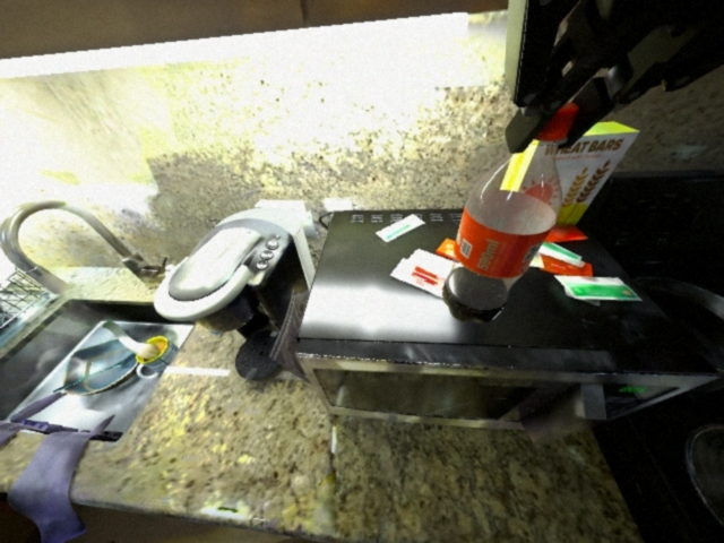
depth at the purple cloth @ <62, 453> ... 499 mm
measured depth of the black microwave @ <391, 363> ... 294 mm
sensor-to-spot at <170, 283> distance ... 393 mm
depth at the coffee maker @ <258, 255> ... 439 mm
the spot at <710, 296> depth ... 477 mm
range to the spot at <371, 523> ... 404 mm
the coffee maker @ <258, 255> distance from the black microwave @ <391, 363> ... 300 mm
